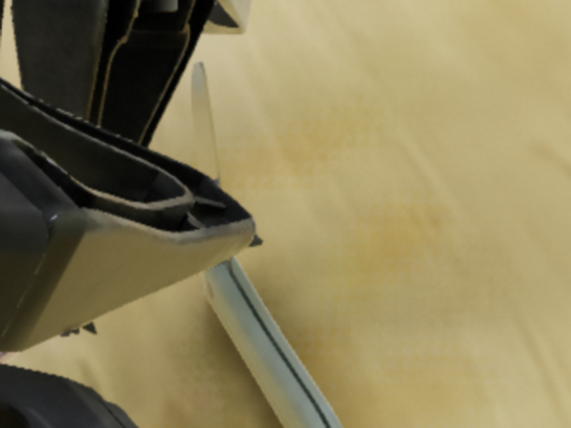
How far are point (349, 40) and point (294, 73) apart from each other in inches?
0.92

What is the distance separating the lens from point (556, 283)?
2.342 feet

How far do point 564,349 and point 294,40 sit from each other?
16.4 centimetres

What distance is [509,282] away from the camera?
0.715 meters

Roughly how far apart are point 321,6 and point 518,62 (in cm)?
6.9

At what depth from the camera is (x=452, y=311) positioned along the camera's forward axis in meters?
0.707

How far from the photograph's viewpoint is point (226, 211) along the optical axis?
365 mm

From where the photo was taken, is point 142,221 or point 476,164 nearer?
point 142,221

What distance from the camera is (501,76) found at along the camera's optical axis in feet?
2.589

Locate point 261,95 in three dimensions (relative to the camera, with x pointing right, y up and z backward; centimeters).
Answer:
(-0.7, 3.6, -78.8)

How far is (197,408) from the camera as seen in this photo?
68.3 centimetres

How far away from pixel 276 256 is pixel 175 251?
1.311 ft

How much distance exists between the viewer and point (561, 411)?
0.675 m

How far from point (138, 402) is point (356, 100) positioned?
0.465 ft

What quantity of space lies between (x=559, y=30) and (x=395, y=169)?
0.279ft

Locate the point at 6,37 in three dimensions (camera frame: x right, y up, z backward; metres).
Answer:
(-0.087, 0.055, -0.819)

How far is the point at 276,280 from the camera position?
72.1 cm

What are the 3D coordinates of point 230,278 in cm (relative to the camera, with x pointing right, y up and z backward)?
(-1.5, -1.7, -69.3)

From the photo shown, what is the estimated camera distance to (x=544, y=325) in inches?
27.60
